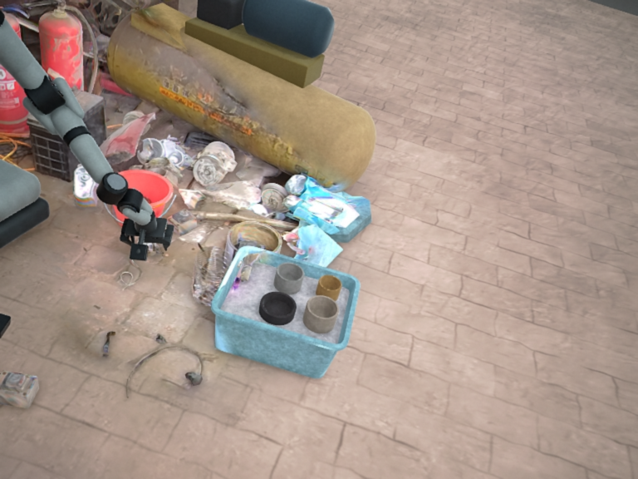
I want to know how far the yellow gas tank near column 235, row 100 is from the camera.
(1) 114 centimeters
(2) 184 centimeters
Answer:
2
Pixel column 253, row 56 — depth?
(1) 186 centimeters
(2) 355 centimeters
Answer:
1
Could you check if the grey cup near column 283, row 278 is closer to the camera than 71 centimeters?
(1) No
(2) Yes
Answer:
1
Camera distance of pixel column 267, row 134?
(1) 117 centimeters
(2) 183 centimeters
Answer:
2
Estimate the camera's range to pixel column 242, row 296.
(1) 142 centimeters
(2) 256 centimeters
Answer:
1
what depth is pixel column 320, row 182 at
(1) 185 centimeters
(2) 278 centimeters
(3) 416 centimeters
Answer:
1
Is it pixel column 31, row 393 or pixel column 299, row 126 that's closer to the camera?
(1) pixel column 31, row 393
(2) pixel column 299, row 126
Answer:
1
